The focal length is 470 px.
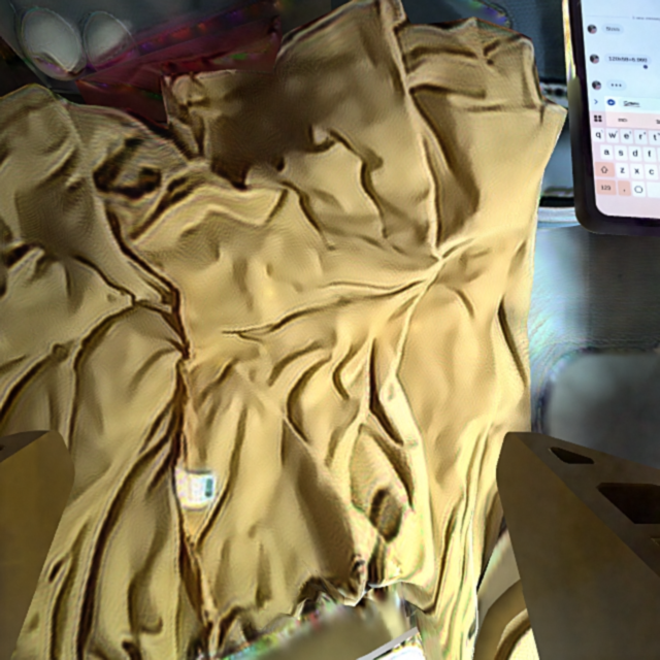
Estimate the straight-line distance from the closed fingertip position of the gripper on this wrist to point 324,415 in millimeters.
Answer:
153

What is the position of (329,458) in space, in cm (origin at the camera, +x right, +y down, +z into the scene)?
(0.0, 6.5, 23.8)

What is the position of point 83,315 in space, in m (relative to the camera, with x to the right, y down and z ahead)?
(-0.125, -0.008, 0.239)

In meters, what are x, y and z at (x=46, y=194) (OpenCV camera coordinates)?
(-0.153, -0.073, 0.256)

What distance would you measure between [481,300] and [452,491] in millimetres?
106

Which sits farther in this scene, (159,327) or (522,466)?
(159,327)

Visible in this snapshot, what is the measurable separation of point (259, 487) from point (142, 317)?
103 mm

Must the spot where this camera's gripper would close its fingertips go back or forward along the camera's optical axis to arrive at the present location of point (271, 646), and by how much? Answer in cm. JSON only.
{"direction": "forward", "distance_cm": 10.3}

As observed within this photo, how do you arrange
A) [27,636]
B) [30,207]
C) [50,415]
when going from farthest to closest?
[30,207], [50,415], [27,636]

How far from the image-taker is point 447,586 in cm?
21.5

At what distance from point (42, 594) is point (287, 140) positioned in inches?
9.50

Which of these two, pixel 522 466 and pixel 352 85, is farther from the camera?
pixel 352 85

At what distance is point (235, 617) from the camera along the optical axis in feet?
0.662

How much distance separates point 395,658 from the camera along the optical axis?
0.606ft

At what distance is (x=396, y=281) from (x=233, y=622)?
178 millimetres

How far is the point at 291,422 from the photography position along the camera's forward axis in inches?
9.66

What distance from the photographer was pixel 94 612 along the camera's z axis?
20.1 centimetres

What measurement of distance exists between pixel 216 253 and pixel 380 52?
11.8 centimetres

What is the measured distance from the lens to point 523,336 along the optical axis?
0.283 meters

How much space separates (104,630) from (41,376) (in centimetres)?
12.4

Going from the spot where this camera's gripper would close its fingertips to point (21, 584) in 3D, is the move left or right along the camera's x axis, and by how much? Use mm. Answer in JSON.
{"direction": "left", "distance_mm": 45}

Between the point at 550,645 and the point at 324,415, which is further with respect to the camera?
the point at 324,415

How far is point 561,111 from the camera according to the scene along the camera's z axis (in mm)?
220

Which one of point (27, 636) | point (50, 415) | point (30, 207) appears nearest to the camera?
point (27, 636)

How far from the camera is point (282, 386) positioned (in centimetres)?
25.1

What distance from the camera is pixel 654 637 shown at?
53mm

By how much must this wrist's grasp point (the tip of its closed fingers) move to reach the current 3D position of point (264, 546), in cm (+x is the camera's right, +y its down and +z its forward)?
(-2.0, 7.5, 12.3)
